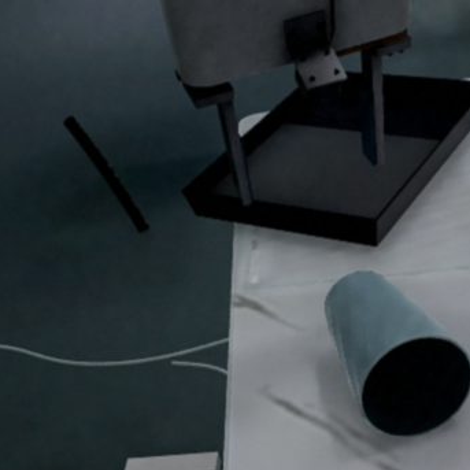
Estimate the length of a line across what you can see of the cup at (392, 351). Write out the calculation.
Real span ≈ 7.7 cm
Opposite edges: (352, 392), (429, 315)
Span in pixels = √((429 − 352)² + (392 − 315)²) = 109 px
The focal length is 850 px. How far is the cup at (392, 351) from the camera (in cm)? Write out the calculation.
Distance from the camera = focal length × real span / span in pixels = 850 × 7.7 / 109 = 60.0 cm
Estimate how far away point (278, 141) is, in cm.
97.6
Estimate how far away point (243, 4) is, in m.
0.514
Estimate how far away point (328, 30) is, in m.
0.545
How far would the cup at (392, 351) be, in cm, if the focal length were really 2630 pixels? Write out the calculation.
Distance from the camera = focal length × real span / span in pixels = 2630 × 7.7 / 109 = 185.8 cm
